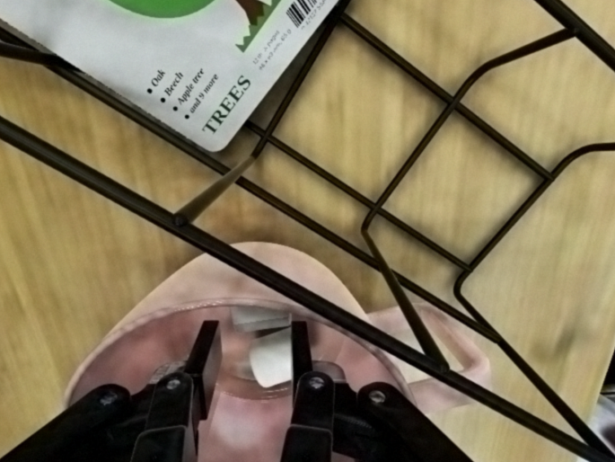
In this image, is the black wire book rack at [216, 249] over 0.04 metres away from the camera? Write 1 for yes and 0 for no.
1
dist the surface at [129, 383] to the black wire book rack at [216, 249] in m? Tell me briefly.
About 0.124 metres, straight-line.
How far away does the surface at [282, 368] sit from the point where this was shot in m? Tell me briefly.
About 0.164 metres from the camera.
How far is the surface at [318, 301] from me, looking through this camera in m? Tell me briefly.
The depth is 0.067 metres.
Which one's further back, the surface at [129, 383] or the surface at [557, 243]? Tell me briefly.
The surface at [557, 243] is farther.
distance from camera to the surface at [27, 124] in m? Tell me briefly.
About 0.152 metres.
